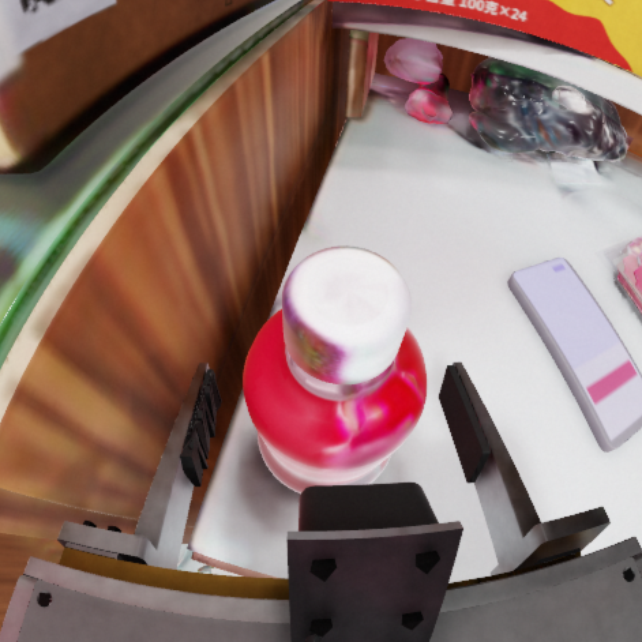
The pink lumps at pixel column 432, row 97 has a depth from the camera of 38.5cm.
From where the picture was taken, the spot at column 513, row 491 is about 10.3cm away.
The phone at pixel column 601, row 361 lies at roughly 23.8cm from the camera.
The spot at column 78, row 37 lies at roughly 10.3cm from the camera.
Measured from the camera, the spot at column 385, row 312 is 9.9cm away.
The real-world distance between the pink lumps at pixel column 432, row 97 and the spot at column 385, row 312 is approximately 39.9cm.
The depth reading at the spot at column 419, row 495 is 6.4cm.
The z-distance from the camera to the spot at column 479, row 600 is 6.7cm.
